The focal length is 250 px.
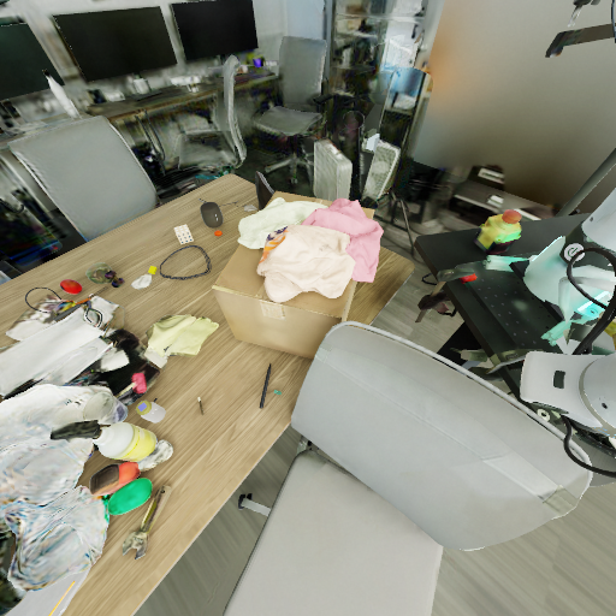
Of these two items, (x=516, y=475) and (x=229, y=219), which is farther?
(x=229, y=219)

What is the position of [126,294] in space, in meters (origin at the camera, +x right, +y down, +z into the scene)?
(-0.690, -0.053, 0.971)

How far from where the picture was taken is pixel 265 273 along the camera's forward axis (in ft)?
2.023

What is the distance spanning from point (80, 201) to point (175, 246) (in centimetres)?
59.6

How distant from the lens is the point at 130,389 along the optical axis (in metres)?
0.742

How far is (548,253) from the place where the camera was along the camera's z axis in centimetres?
55.6

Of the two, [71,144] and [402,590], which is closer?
[402,590]

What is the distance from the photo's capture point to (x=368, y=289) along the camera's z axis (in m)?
0.983

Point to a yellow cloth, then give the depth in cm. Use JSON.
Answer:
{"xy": [171, 330], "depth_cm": 81.9}

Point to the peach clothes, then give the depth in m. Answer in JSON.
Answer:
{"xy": [286, 268], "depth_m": 0.613}

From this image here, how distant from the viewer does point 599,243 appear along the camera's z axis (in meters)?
0.450

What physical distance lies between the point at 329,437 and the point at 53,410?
27.15 inches

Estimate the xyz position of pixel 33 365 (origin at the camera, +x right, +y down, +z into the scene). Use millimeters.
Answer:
(-797, 166, 738)

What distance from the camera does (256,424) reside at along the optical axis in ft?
2.298

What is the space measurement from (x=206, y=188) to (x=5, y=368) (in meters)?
1.121

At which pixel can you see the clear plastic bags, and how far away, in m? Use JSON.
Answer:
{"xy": [40, 521], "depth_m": 0.509}

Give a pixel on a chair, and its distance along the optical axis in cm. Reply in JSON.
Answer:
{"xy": [461, 451], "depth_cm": 42.3}

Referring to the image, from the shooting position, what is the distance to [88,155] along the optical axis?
1223mm

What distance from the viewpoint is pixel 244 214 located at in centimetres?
126.8

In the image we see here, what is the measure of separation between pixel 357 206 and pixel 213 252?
65.4cm

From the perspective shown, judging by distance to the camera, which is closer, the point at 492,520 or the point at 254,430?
the point at 492,520
